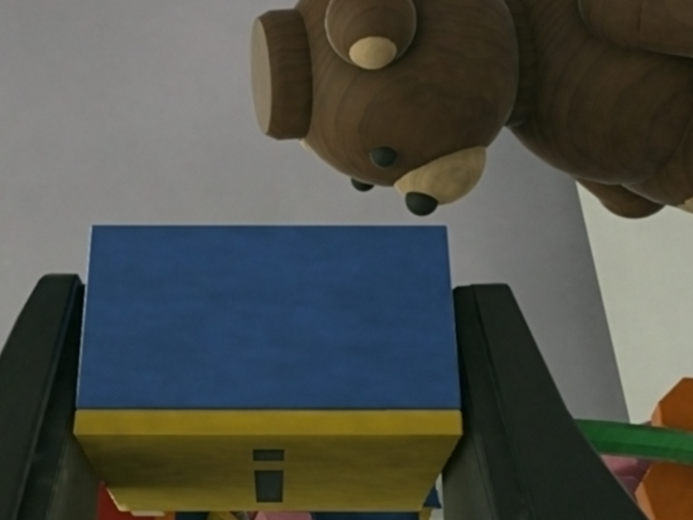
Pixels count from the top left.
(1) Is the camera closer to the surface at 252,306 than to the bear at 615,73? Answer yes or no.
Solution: yes
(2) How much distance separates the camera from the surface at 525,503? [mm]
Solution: Relative to the camera, the surface at 525,503 sits at a depth of 115 mm.
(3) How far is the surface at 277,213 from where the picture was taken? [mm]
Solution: From where the picture was taken, the surface at 277,213 is about 693 mm away.
